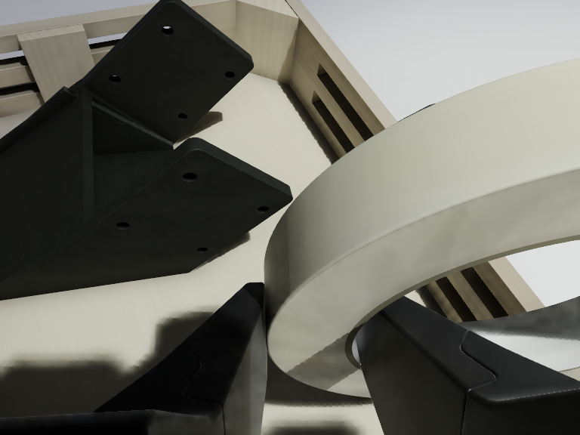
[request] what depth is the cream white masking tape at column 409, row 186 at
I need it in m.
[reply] 0.062 m
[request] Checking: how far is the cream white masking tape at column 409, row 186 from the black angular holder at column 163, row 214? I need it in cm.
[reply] 13.1 cm
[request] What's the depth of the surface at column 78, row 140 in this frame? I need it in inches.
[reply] 8.0 in
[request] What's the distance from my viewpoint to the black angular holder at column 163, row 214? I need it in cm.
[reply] 17.6 cm
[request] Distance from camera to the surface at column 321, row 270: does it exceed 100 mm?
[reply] no
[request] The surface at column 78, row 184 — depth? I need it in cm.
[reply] 19.0 cm
